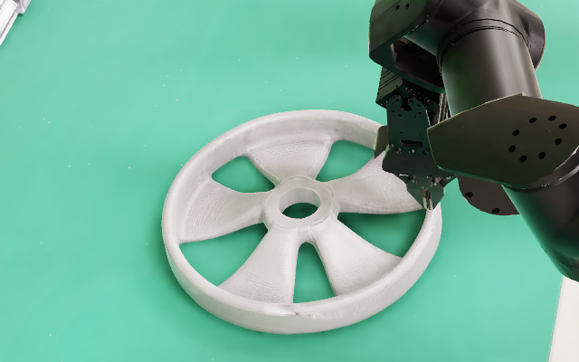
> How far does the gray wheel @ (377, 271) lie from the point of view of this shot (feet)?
5 feet
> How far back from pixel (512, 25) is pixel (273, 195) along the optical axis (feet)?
1 foot
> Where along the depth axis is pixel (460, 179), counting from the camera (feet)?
4 feet
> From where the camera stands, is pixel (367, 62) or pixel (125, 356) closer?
pixel (125, 356)
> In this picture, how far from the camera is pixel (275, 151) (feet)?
6 feet
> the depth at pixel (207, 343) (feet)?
5 feet
